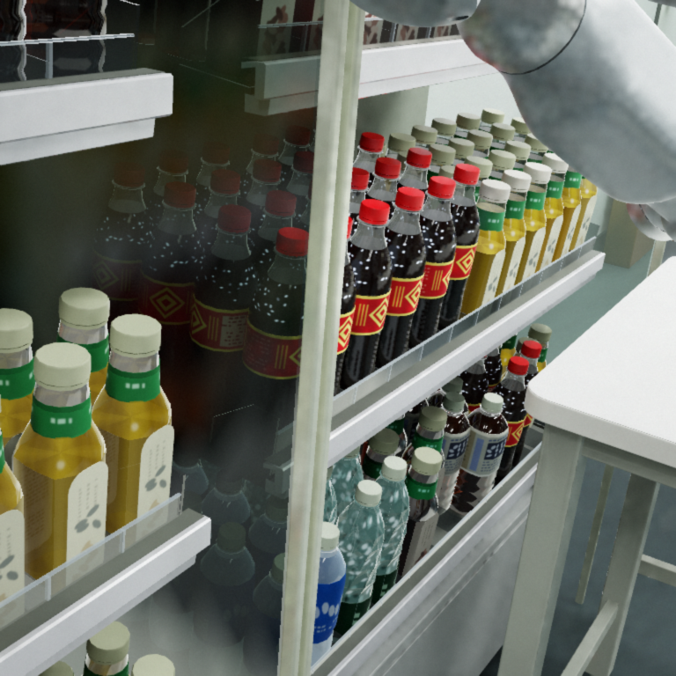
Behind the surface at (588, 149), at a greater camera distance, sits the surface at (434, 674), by 70.1 cm.
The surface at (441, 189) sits 104.2 cm from the camera.
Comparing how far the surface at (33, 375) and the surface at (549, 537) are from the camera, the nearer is the surface at (33, 375).
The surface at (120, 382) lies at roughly 70.0 cm from the camera.
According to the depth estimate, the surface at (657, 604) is 180.5 cm from the camera.
